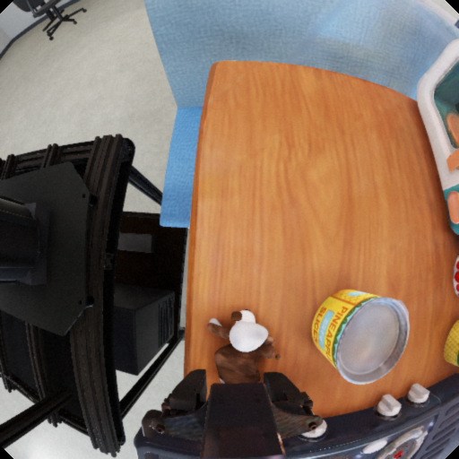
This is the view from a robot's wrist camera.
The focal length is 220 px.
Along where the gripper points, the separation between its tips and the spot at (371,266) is 1.3cm.
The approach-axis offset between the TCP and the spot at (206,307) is 1.8cm.
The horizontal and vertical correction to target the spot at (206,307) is 2.5cm to the left and 6.2cm up.
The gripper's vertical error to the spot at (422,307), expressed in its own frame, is 4.0cm up.
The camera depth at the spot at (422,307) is 16.4cm.
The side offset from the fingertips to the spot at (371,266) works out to 13.0cm to the right.
